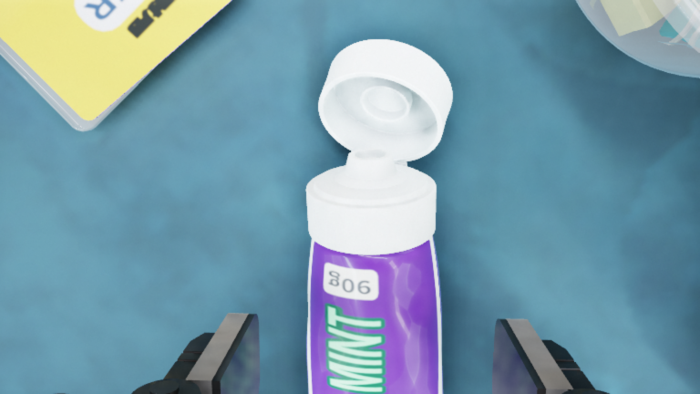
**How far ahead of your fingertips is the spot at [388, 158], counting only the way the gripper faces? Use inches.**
Approximately 0.3 in.

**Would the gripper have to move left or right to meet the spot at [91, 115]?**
That's left.

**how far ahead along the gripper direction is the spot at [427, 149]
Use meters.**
Approx. 0.021 m.

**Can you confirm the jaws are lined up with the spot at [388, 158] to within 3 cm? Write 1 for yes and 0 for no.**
0

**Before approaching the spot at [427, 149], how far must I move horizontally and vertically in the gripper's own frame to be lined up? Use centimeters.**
Move the gripper 1.3 cm right and 4.8 cm up.

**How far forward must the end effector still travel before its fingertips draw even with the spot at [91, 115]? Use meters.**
About 0.030 m along the axis.

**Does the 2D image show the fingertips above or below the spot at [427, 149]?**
The fingertips appear below the spot at [427, 149] in the 2D image.

